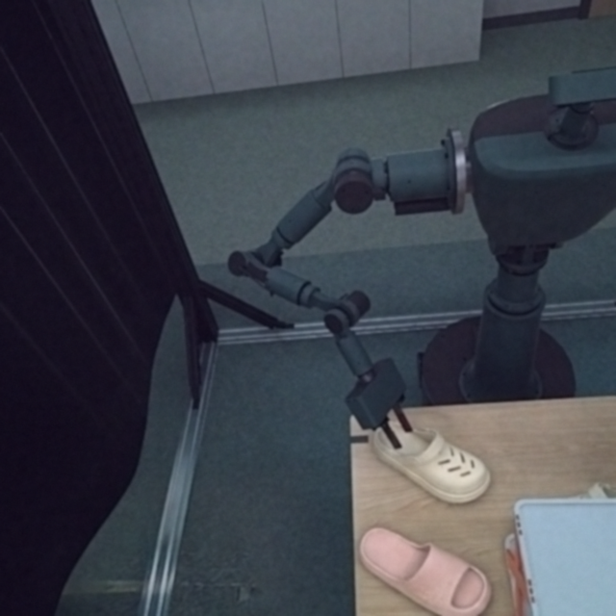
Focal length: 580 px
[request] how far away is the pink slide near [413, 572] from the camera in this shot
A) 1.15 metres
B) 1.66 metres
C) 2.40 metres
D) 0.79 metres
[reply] A
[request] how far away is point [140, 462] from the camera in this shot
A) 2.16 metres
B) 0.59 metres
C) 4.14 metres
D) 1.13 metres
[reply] A
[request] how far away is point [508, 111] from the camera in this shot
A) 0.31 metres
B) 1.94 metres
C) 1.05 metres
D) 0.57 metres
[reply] C
